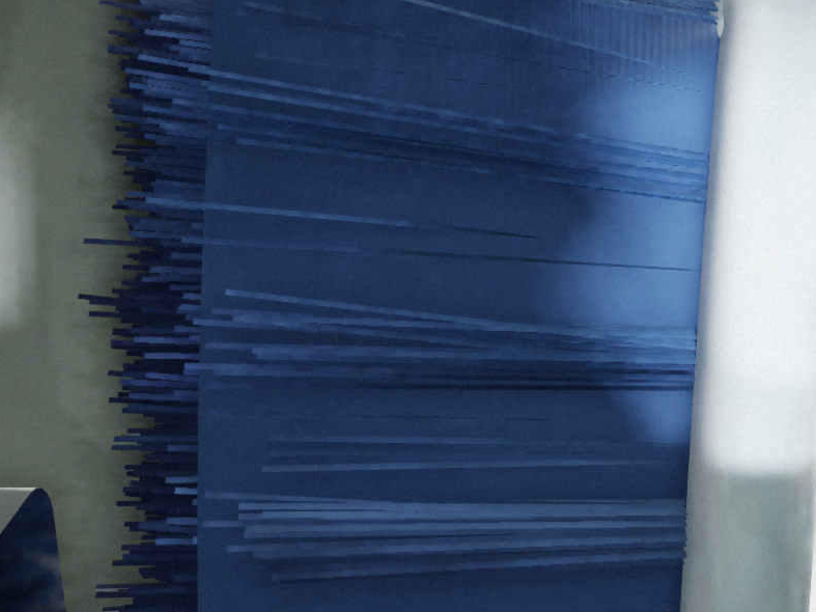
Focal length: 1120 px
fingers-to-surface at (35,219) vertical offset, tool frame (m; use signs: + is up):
+0.030
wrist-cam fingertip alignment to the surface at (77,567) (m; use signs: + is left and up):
[+0.052, -0.017]
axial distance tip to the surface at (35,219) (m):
0.017
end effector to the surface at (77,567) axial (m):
0.015
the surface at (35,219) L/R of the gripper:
left
